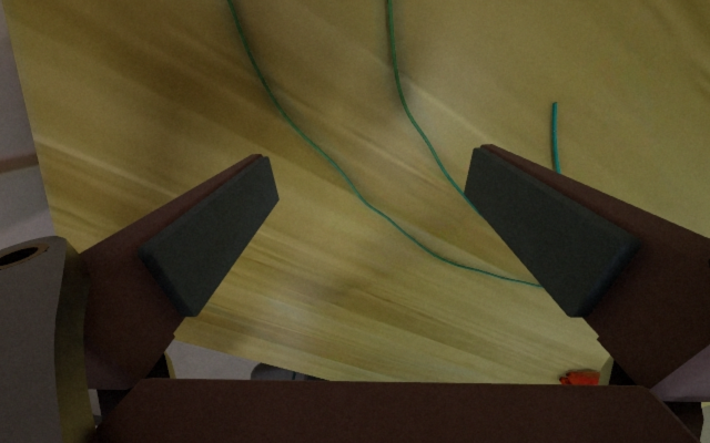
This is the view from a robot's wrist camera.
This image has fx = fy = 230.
How far into the scene is the spot at [596, 259], counting from the camera, in centimeters? Number only.

4.1

what depth is the spot at [296, 349] at
Answer in centimeters. Number only.

33.2

Estimate how far the spot at [527, 150] lies from the spot at [601, 59] in the physical scene. Answer in centimeters. Number only.

6.1

Measure how far the spot at [363, 110] and the spot at [520, 105] are from each other. Answer in centimeters. Number only.

10.8

The spot at [527, 150] is how far from the camera, in centimeters? Number only.

17.5

